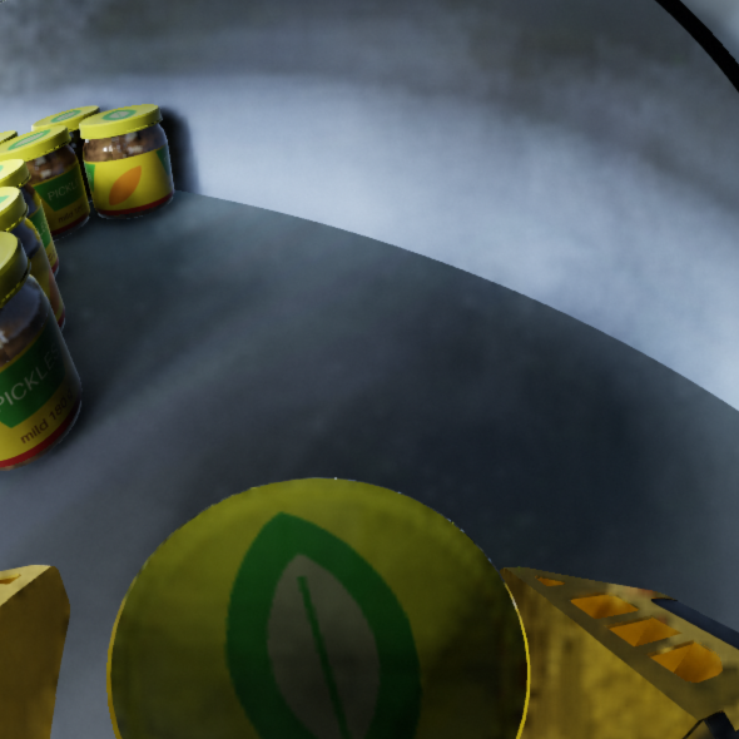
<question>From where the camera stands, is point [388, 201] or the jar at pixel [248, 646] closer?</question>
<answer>the jar at pixel [248, 646]</answer>
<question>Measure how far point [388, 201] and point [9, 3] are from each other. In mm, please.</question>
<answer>around 454 millimeters</answer>
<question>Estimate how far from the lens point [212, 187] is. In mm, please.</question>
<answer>around 356 millimeters</answer>
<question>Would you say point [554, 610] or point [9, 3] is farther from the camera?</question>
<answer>point [9, 3]</answer>
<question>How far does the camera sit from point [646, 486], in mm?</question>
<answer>around 193 millimeters</answer>
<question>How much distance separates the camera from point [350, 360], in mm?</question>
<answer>around 225 millimeters</answer>
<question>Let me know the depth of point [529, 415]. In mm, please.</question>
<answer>around 215 millimeters</answer>
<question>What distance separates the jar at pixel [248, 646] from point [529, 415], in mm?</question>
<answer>around 184 millimeters</answer>
